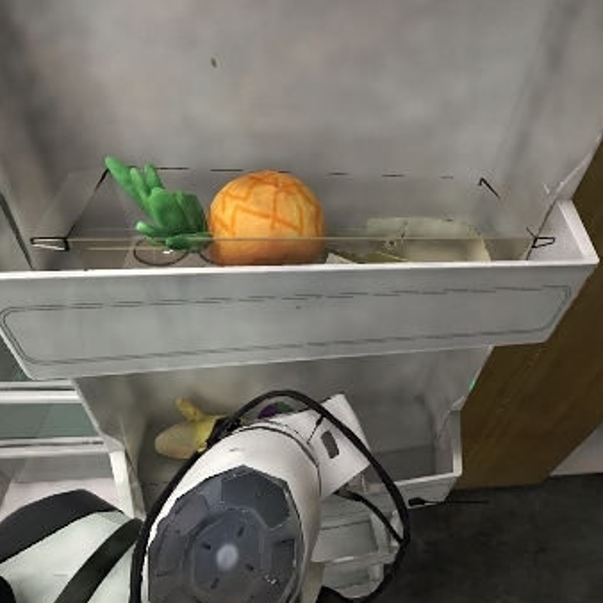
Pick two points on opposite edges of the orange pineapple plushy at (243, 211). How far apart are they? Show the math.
Actual size ≈ 13.0 cm
Opposite edges: (137, 202), (324, 219)
Apparent size = sqrt((324 - 137)^2 + (219 - 202)^2) = 188 px
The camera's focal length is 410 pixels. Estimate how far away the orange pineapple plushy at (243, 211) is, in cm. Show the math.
Depth = focal length * actual size / apparent size = 410 * 13.0 / 188 = 28.4 cm
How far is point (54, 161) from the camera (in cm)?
33.6
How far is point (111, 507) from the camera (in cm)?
26.1
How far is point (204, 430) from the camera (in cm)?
53.7
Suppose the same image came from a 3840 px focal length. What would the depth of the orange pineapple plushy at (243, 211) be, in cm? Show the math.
Depth = focal length * actual size / apparent size = 3840 * 13.0 / 188 = 265.5 cm
